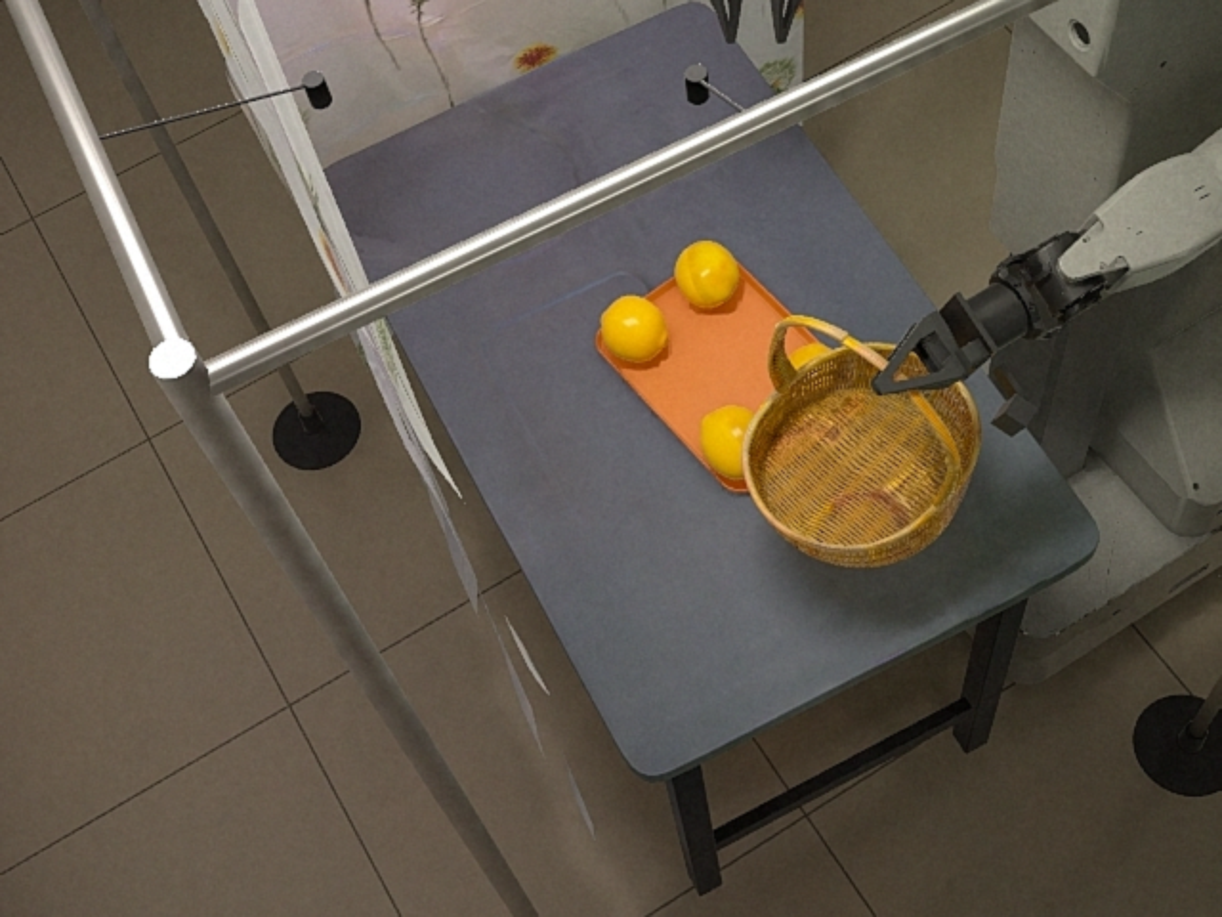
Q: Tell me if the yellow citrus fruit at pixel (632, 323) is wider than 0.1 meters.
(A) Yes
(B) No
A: (B)
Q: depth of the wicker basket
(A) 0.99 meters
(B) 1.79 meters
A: (B)
